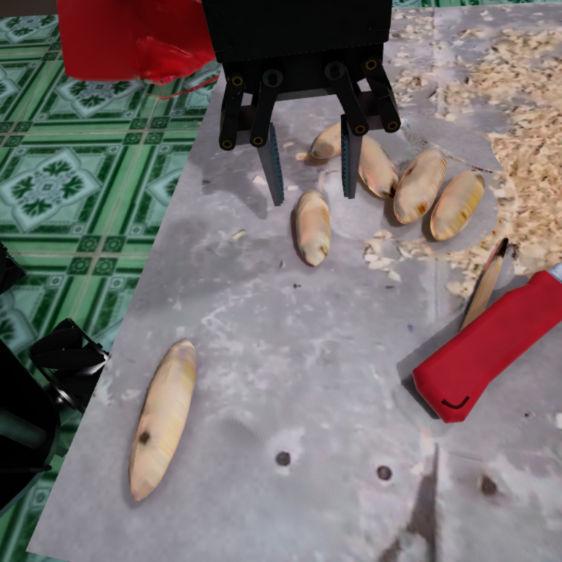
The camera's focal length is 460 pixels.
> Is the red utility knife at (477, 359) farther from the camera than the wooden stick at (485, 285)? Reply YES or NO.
NO
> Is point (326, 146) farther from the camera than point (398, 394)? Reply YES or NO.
YES
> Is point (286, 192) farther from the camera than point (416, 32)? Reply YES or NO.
NO
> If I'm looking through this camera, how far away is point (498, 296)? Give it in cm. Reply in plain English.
34.9 centimeters, roughly.
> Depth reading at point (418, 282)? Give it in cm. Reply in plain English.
I'd say 36.4 centimeters.
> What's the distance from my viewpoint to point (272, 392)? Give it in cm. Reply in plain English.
I'd estimate 32.8 centimeters.
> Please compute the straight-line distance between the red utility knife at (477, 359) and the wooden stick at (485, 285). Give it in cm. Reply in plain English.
It's about 7.1 centimeters.
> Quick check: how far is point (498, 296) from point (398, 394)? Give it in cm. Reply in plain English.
Around 11.1 centimeters, point to point.
